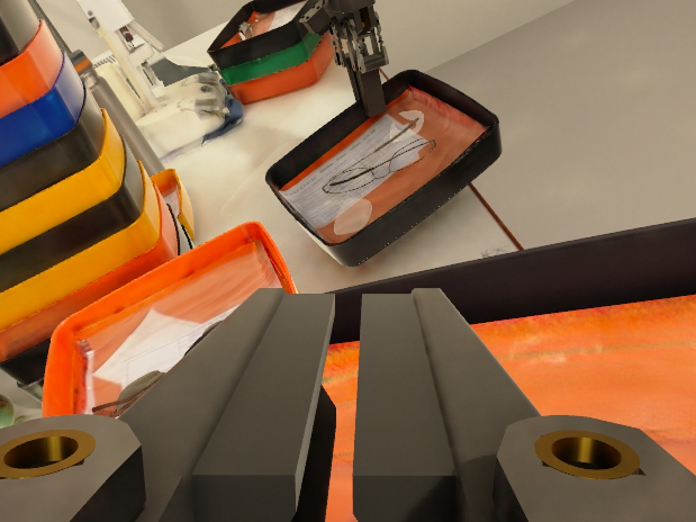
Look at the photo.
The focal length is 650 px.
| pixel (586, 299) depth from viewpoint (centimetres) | 19.6 |
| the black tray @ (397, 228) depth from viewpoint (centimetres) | 65.7 |
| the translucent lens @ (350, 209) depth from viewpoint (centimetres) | 70.2 |
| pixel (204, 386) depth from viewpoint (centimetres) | 6.2 |
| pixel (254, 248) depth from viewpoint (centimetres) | 65.2 |
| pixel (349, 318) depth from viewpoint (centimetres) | 21.9 |
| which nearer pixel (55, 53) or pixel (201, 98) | pixel (55, 53) |
